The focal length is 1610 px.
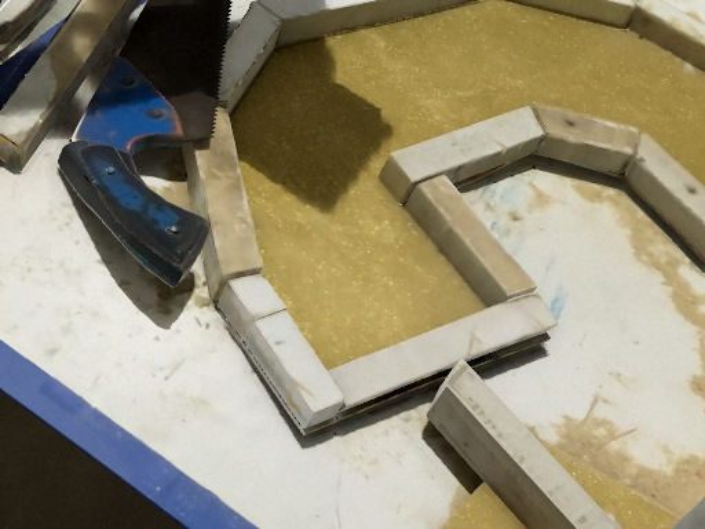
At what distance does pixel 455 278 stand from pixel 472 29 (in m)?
0.256

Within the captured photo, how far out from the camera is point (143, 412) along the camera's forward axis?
932 mm

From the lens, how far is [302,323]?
1.002 m

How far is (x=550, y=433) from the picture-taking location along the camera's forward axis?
1022mm

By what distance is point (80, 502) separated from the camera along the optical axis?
1.608 meters

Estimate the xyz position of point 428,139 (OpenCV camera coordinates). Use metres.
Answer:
(0.052, -0.085, 1.104)

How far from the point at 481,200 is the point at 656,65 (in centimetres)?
23.2

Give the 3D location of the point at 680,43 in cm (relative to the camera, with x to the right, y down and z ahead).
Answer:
(26.0, -17.5, 127.6)

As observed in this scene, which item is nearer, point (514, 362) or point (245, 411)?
point (245, 411)

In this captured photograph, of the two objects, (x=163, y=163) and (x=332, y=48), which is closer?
(x=163, y=163)

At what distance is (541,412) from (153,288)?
0.259 metres

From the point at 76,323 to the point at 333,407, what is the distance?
16.1 centimetres

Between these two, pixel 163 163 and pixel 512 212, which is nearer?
pixel 163 163

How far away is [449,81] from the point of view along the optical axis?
46.69 inches

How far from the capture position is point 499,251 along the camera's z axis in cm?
105.6

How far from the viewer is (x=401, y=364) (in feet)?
3.217

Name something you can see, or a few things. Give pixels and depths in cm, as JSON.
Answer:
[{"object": "long whitish-grey bar", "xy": [511, 471], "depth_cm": 93.9}, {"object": "long wooden plank", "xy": [48, 76], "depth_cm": 103.4}, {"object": "hand saw", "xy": [160, 66], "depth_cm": 107.8}]

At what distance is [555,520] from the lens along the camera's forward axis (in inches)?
36.47
